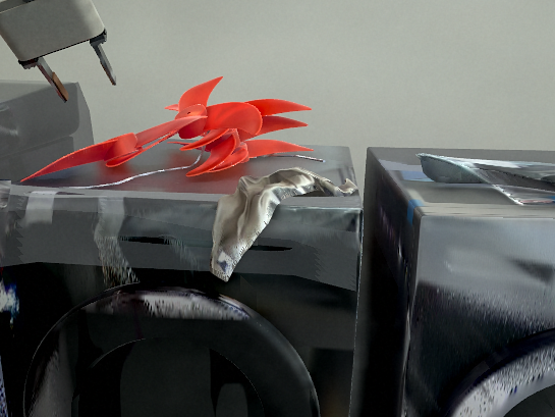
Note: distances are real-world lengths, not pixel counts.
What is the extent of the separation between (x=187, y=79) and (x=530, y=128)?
137.1cm

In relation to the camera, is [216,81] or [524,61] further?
[524,61]

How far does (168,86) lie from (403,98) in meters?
0.945

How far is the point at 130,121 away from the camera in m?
2.228

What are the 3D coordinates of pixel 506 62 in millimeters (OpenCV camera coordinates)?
(873, -556, 2015)

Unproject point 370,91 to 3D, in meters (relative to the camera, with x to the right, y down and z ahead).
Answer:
(0.366, -0.462, 2.096)

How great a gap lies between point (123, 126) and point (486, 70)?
4.823 feet

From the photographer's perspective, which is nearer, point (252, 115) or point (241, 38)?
point (252, 115)

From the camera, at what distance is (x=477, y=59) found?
6.636 feet

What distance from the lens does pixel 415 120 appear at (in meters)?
2.110

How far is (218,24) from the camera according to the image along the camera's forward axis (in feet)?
6.837

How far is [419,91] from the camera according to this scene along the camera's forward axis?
207.7cm

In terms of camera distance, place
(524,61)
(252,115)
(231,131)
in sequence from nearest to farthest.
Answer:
1. (252,115)
2. (231,131)
3. (524,61)

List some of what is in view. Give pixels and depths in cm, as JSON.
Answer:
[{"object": "beige cloth", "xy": [234, 240], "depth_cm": 79.6}, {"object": "red fan blade", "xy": [141, 139], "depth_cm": 102.0}]

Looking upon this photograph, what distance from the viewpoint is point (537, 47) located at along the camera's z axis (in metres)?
1.989

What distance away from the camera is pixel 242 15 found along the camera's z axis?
6.775 ft

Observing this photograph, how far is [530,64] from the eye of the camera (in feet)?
6.589

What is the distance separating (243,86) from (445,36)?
31.52 inches
